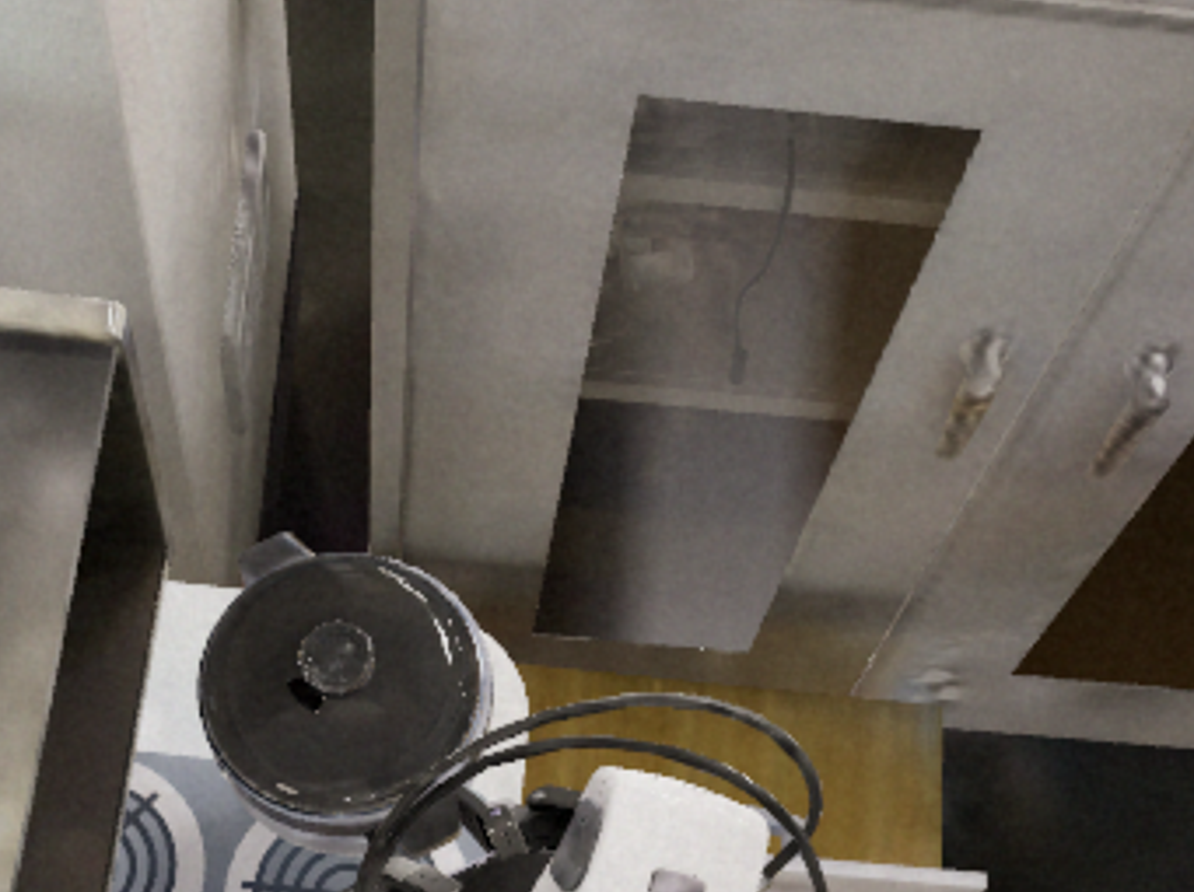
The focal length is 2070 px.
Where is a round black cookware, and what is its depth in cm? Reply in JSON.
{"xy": [362, 645], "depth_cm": 85.1}
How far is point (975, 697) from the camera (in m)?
1.899
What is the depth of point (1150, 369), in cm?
134.1
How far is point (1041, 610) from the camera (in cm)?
171.6
